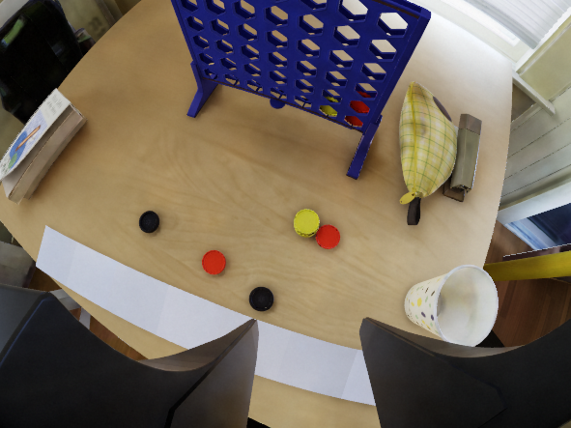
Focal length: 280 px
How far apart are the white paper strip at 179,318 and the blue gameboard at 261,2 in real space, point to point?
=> Approximately 37.6 centimeters
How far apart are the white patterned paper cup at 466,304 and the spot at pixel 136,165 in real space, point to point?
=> Approximately 50.3 centimeters
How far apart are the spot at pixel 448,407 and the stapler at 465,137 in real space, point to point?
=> Approximately 41.5 centimeters
